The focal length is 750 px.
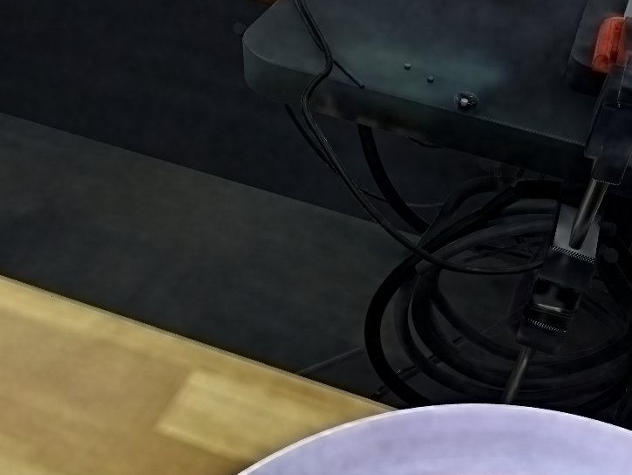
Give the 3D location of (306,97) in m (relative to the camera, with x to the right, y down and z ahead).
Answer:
(-0.003, -0.058, 0.319)

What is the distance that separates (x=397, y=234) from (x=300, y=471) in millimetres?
111

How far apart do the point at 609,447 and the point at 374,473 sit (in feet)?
0.247

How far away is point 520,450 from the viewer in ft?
0.769

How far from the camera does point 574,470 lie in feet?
0.760

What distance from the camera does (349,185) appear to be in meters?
0.300

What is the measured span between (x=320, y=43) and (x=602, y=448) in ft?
0.684

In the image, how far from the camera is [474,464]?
235 mm

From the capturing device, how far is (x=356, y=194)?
0.983 feet

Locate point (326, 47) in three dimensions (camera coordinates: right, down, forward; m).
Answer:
(0.005, -0.082, 0.336)

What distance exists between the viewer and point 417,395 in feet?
1.320

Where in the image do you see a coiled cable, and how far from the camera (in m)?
[374,345], 0.381 m

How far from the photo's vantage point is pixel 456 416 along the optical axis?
233mm

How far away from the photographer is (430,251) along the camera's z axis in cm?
35.1
